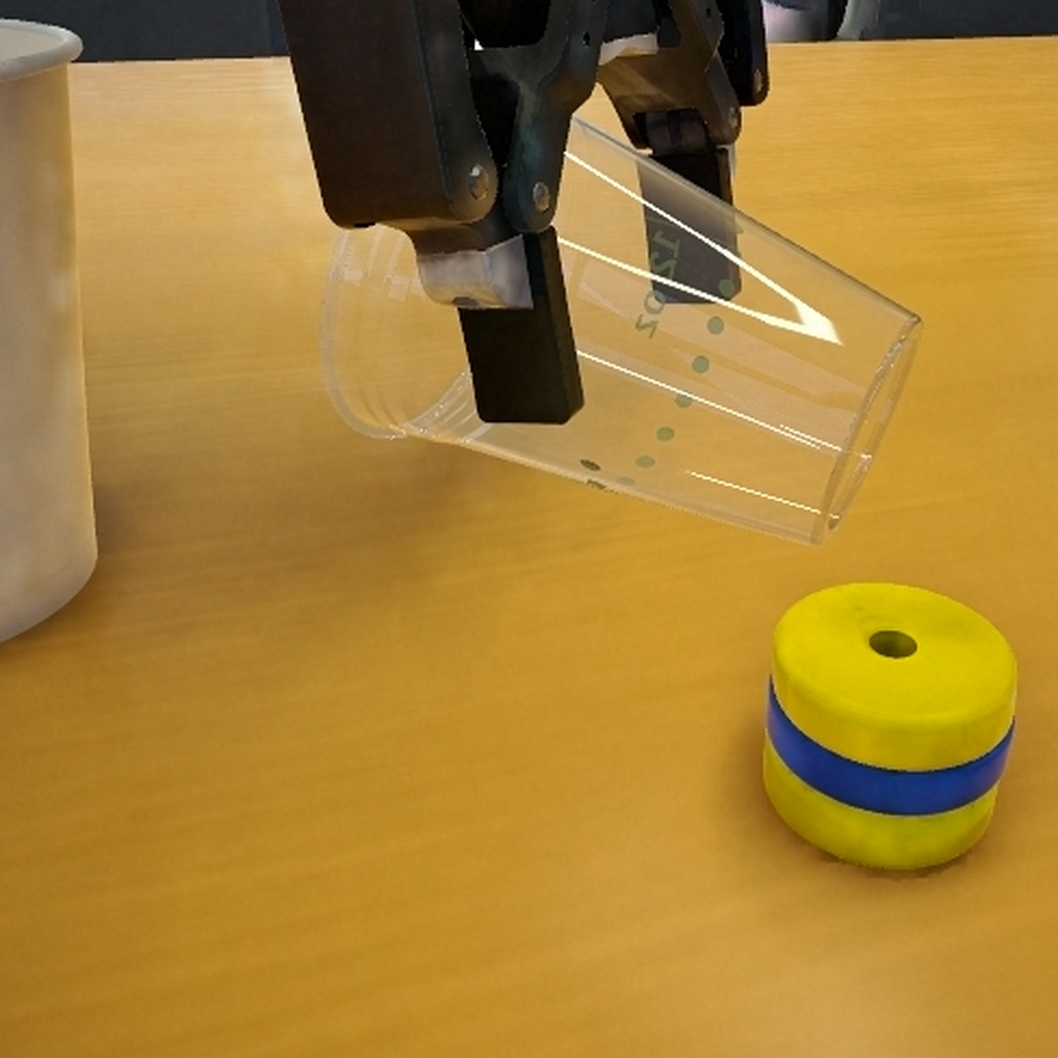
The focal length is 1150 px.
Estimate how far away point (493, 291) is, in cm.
20.3
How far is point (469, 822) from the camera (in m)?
0.182
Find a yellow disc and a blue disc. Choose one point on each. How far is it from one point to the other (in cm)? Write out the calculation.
Yellow disc: pixel (885, 649), depth ~ 18.4 cm
Blue disc: pixel (857, 777), depth ~ 16.9 cm
Offset across the image ~ 1.7 cm
Depth offset = 18.4 - 16.9 = 1.5 cm
Straight-line distance = sqrt(offset across the image**2 + depth offset**2) = sqrt(1.7**2 + 1.5**2) = 2.3 cm
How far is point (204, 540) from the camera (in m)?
0.257
